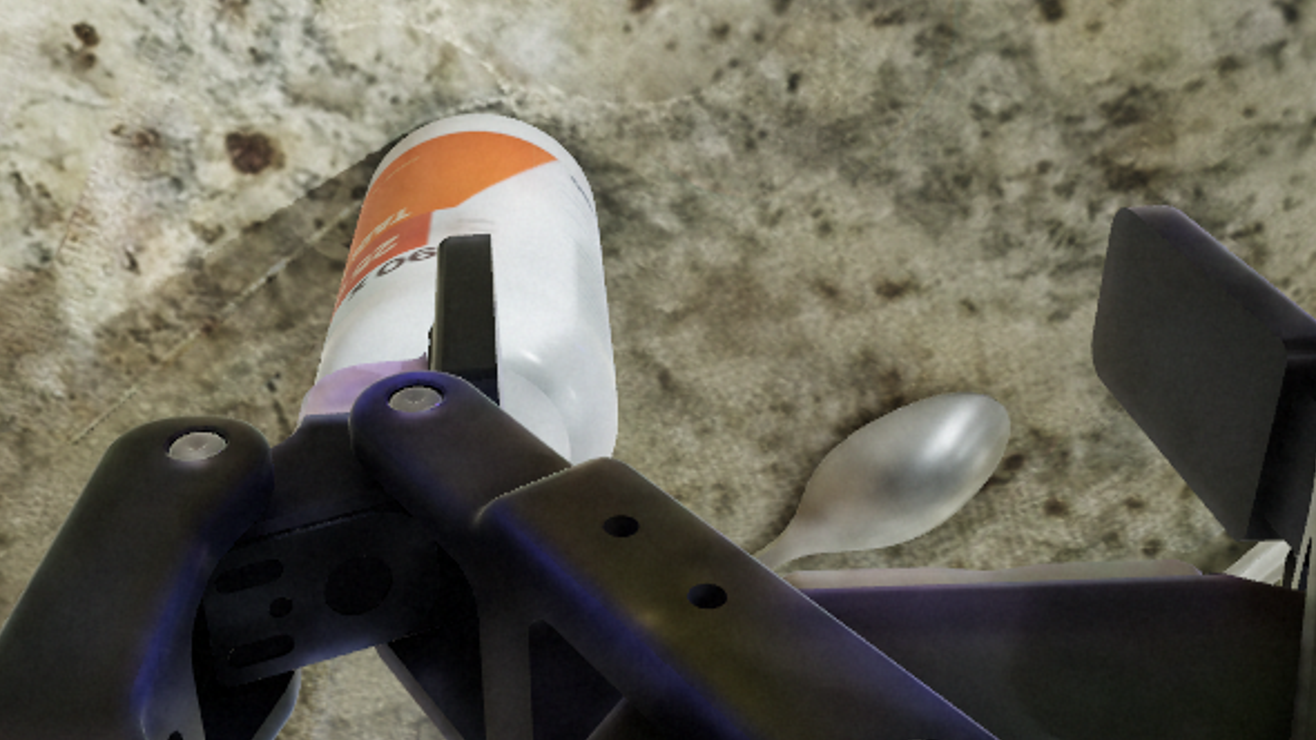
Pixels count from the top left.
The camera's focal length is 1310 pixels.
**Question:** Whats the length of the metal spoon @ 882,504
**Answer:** 6.1 cm

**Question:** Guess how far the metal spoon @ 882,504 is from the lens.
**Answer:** 30.3 cm

